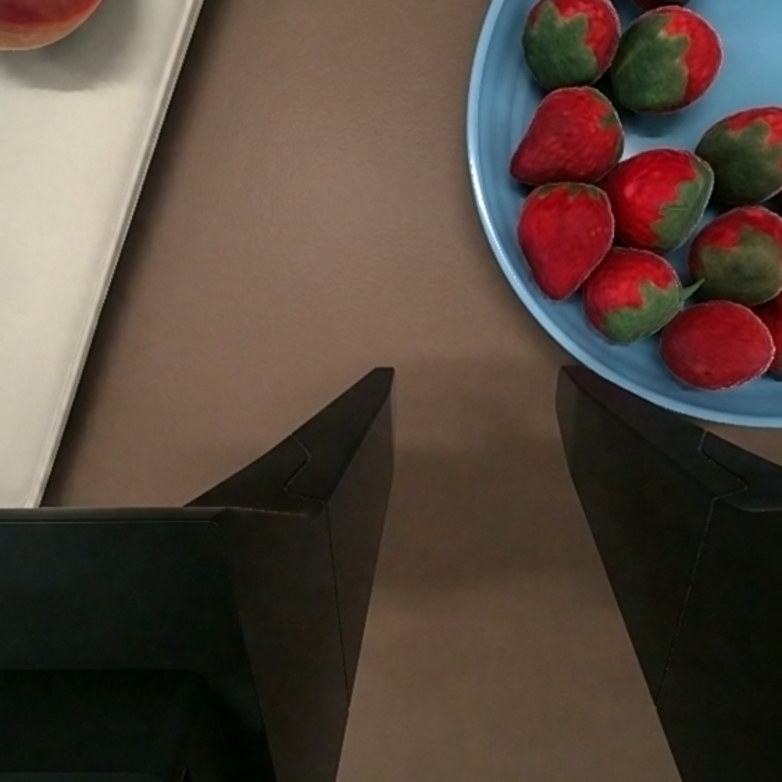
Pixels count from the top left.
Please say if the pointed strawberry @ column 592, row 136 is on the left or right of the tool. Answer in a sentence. Relative to the gripper, the pointed strawberry @ column 592, row 136 is on the right.
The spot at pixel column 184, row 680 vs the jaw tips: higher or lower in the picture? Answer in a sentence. The spot at pixel column 184, row 680 is lower in the picture.
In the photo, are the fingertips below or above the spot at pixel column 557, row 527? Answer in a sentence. The fingertips appear above the spot at pixel column 557, row 527 in the photo.
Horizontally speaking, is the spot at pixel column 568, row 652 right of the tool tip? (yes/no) Yes
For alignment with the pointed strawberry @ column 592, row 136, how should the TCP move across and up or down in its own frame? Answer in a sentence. Aligning the claw with the pointed strawberry @ column 592, row 136 in the gripper frame takes 4.2 cm to the right and 4.3 cm up.
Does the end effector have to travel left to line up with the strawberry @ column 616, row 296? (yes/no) No
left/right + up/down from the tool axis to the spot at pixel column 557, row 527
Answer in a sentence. The planar move that aligns the end effector with the spot at pixel column 557, row 527 is 4.3 cm to the right and 10.3 cm down.
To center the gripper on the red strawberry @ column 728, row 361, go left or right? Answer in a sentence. Aligning the TCP with the red strawberry @ column 728, row 361 requires a shift to the right.
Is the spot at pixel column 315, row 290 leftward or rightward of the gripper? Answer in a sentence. Measured against the claw, the spot at pixel column 315, row 290 lies left.
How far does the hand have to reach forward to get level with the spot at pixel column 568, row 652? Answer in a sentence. Measured along the approach axis, the fingertips are short of the spot at pixel column 568, row 652 by 4.9 cm.
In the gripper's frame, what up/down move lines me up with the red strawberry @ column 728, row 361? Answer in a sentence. The up/down offset of the red strawberry @ column 728, row 361 from the tool axis, in the tool frame, is 1.9 cm down.
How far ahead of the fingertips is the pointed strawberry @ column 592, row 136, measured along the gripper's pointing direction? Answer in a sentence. The axial distance from the jaws to the pointed strawberry @ column 592, row 136 is 8.3 cm.
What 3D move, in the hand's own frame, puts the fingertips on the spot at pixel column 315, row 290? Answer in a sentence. The fingertips will meet the spot at pixel column 315, row 290 after a gripper-frame move of 5.5 cm to the left, 1.8 cm down and 10.9 cm forward.
